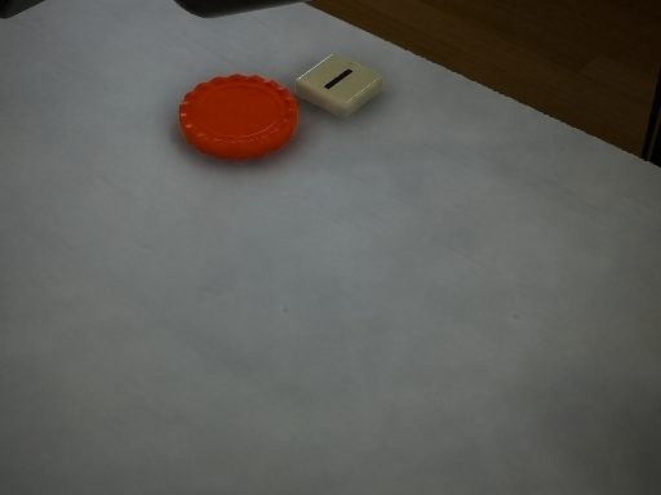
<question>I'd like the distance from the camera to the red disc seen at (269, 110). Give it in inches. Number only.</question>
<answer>12.1</answer>
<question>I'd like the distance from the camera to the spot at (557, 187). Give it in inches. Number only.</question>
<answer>11.5</answer>
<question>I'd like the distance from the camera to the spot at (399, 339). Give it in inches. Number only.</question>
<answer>10.1</answer>
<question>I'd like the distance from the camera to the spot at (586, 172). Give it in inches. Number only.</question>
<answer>11.7</answer>
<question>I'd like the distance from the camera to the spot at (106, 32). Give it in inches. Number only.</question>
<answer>13.4</answer>
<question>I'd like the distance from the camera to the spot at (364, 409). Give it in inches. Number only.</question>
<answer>9.5</answer>
